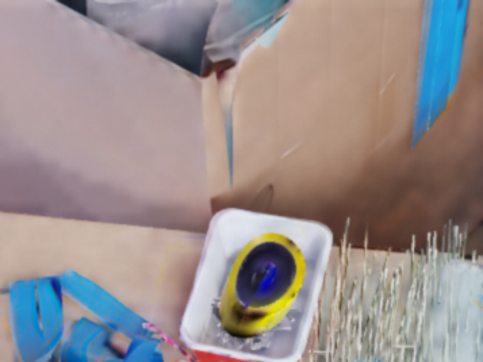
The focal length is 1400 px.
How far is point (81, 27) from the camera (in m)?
1.33
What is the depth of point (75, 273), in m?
1.39
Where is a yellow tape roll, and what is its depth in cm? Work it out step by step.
Position in the image: (263, 276)
Edges: (236, 337), (286, 237)
Size in the image = √((286 - 236)² + (337 - 237)²) = 112 px
Real size ≈ 11.1 cm
Distance = focal length · real size / size in the image = 1400 · 11.1 / 112 = 138.8 cm
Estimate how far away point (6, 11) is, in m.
1.40
